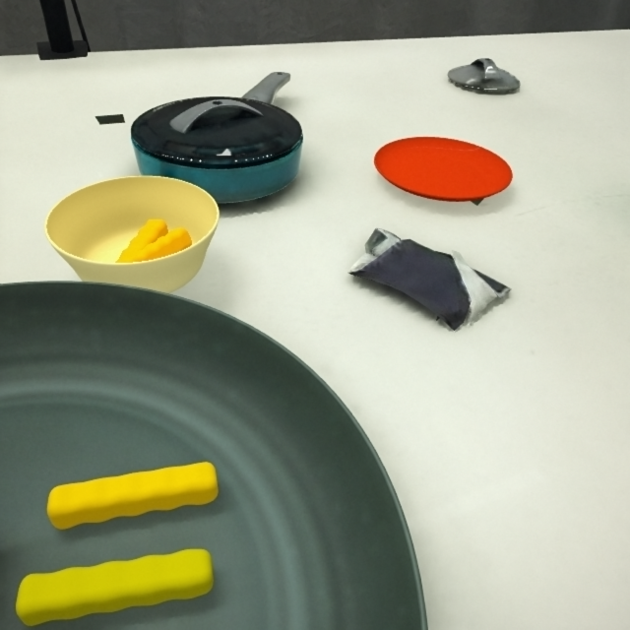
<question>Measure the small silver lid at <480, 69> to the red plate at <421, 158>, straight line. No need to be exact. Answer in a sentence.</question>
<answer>Taking depth into account, the small silver lid at <480, 69> and the red plate at <421, 158> are 0.22 m apart.</answer>
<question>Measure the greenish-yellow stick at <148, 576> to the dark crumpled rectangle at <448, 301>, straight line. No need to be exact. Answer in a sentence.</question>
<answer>Taking depth into account, the greenish-yellow stick at <148, 576> and the dark crumpled rectangle at <448, 301> are 0.19 m apart.</answer>
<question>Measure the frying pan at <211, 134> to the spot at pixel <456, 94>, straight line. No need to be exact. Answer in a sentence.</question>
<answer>Taking depth into account, the frying pan at <211, 134> and the spot at pixel <456, 94> are 0.29 m apart.</answer>
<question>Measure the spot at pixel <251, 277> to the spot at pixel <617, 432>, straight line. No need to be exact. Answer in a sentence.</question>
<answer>Taking depth into account, the spot at pixel <251, 277> and the spot at pixel <617, 432> are 0.19 m apart.</answer>
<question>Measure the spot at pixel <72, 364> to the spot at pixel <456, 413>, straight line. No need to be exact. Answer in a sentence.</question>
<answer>Taking depth into account, the spot at pixel <72, 364> and the spot at pixel <456, 413> are 0.16 m apart.</answer>
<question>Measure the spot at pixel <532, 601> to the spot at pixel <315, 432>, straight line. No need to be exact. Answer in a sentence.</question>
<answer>Taking depth into account, the spot at pixel <532, 601> and the spot at pixel <315, 432> are 0.09 m apart.</answer>
